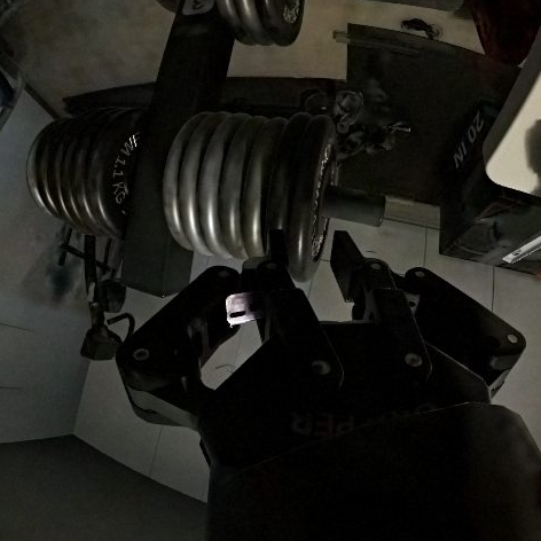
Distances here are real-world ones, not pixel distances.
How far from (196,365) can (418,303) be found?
0.093 metres

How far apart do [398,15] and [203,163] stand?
115.5 cm

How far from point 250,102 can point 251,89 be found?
0.097 m

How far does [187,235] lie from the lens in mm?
230

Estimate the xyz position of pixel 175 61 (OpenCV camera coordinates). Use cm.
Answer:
(-8.3, -19.0, 23.7)

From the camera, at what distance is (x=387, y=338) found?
0.084 meters

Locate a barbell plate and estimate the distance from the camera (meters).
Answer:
[189,189], 0.206 meters

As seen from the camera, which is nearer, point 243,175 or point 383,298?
point 383,298

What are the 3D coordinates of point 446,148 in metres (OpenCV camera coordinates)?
(0.933, -0.618, 1.410)

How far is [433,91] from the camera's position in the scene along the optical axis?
3.597 feet

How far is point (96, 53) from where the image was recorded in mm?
1228

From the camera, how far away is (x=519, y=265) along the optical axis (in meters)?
1.347

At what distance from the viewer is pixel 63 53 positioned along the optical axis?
3.987ft

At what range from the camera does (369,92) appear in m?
1.227

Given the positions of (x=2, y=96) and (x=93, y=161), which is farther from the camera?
(x=2, y=96)

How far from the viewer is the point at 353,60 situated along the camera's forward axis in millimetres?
1078

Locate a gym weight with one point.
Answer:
(299, 244)

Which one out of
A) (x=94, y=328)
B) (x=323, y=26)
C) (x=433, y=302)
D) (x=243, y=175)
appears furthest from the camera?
(x=94, y=328)

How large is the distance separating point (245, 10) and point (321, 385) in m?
0.293
